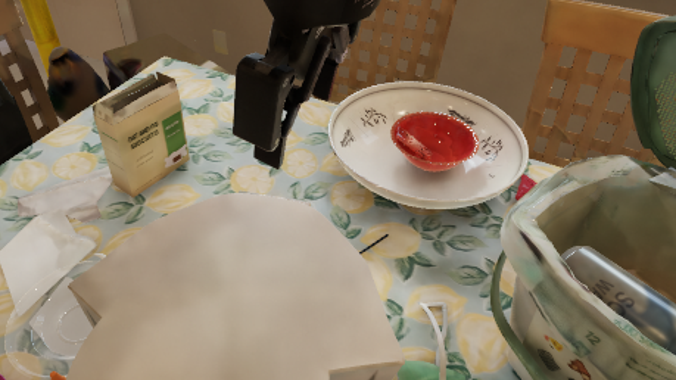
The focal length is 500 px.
**Question:** Which is the more distant of the surface at [286, 323] and the cardboard box at [139, 139]?
**Answer:** the cardboard box at [139, 139]

**Question:** What depth would a depth sensor at the camera report for the surface at [12, 92]? Round it.
**Answer:** 103 centimetres

**Question:** depth from camera for the surface at [441, 121]
Round it.
**Answer:** 93 centimetres

**Question:** How far is the surface at [343, 178] from where the picture was taken? Round it.
**Answer:** 88 centimetres

**Question:** which of the surface at [21, 217] and the surface at [614, 8] does the camera see from farther away
**Answer:** the surface at [614, 8]

**Question:** What's the z-distance of the surface at [516, 136] from the camera? Round it.
**Answer:** 88 centimetres

